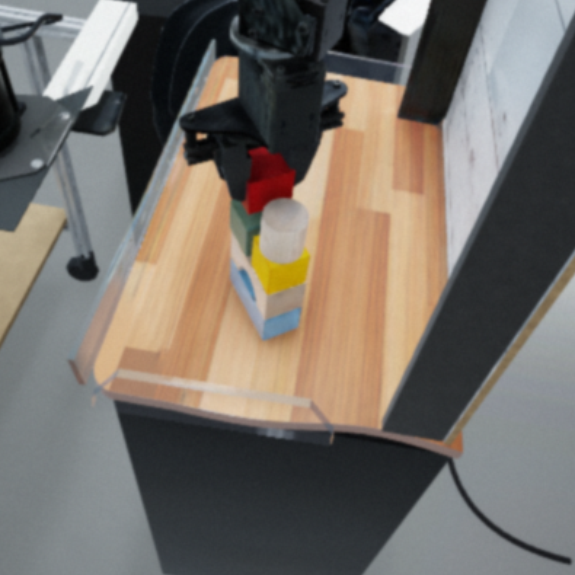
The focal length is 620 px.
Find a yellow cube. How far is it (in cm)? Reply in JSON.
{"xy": [275, 272], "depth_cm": 38.7}
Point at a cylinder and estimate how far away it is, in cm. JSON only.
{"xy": [291, 232], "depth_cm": 36.3}
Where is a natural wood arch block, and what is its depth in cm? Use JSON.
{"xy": [264, 303], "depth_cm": 41.3}
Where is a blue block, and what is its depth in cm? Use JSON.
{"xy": [242, 277], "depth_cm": 44.7}
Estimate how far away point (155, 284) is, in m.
0.470
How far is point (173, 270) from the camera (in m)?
0.481
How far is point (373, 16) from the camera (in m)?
0.833
